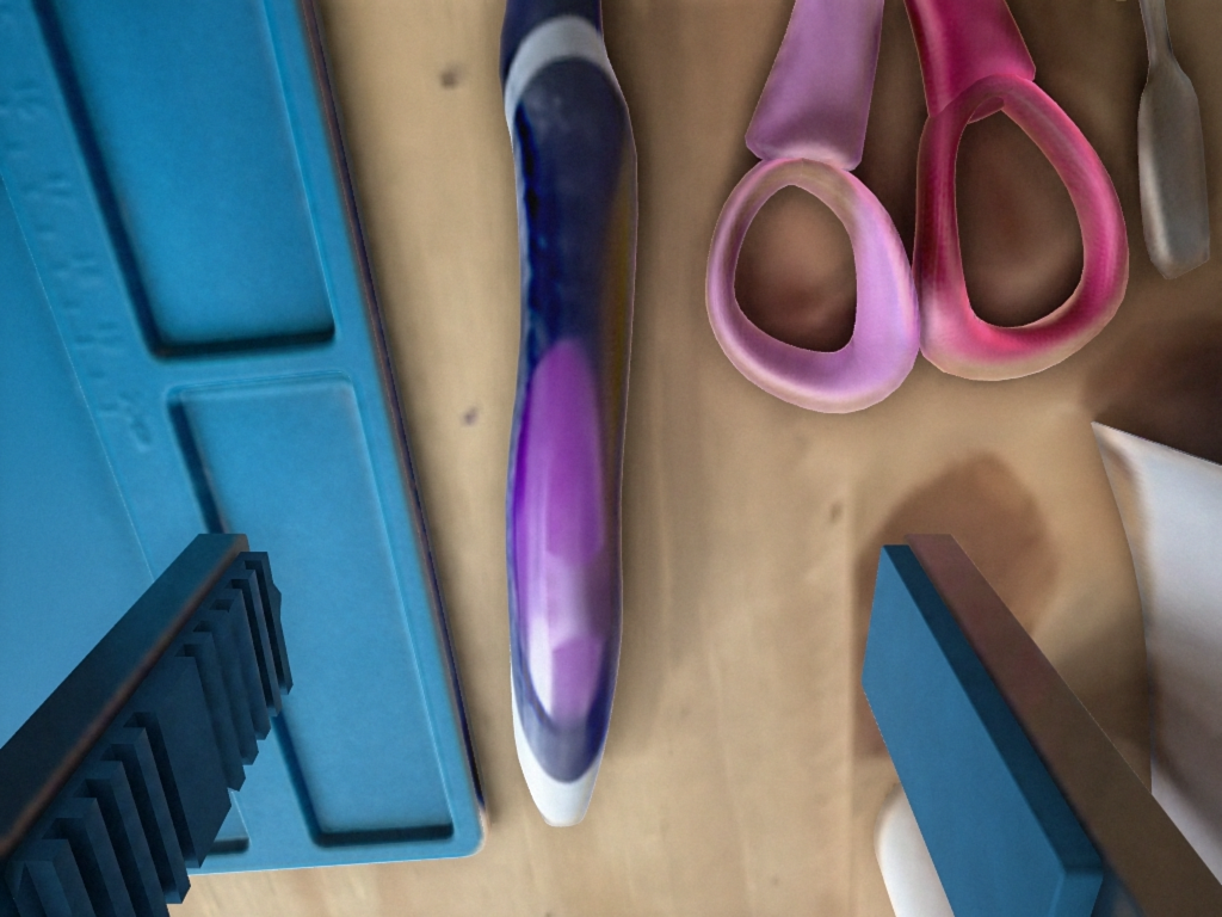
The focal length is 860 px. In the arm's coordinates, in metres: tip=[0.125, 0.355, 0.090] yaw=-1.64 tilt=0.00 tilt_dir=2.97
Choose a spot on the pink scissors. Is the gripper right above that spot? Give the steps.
Pink scissors: pixel (801, 136)
Where the gripper would land: (579, 554)
Error right in the picture ≈ 0.027 m
Error up in the picture ≈ 0.056 m
Picture right, in the arm's axes = (cos(yaw), sin(yaw)) = (cos(-1.64), sin(-1.64)) = (-0.069, -0.998)
Picture up, in the arm's axes = (-sin(yaw), cos(yaw)) = (0.998, -0.069)
Move = error right * picture right + error up * picture up = 0.027 * (-0.069, -0.998) + 0.056 * (0.998, -0.069) = (0.054, -0.031) m
Goal = tip + move = (0.125, 0.355) + (0.054, -0.031) = (0.179, 0.324) m
Length of the move = sqrt(0.054^2 + (-0.031)^2) = 0.062 m
Lined up (within 0.02 m)? 0.062 >= 0.02, so no
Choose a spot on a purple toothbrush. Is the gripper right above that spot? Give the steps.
Purple toothbrush: pixel (568, 276)
Where the gripper would land: (579, 554)
Error right in the picture ≈ -0.002 m
Error up in the picture ≈ 0.040 m
Picture right, in the arm's axes = (cos(yaw), sin(yaw)) = (cos(-1.64), sin(-1.64)) = (-0.069, -0.998)
Picture up, in the arm's axes = (-sin(yaw), cos(yaw)) = (0.998, -0.069)
Move = error right * picture right + error up * picture up = -0.002 * (-0.069, -0.998) + 0.040 * (0.998, -0.069) = (0.040, -0.001) m
Goal = tip + move = (0.125, 0.355) + (0.040, -0.001) = (0.165, 0.354) m
Length of the move = sqrt(0.040^2 + (-0.001)^2) = 0.040 m
Lined up (within 0.02 m)? 0.040 >= 0.02, so no
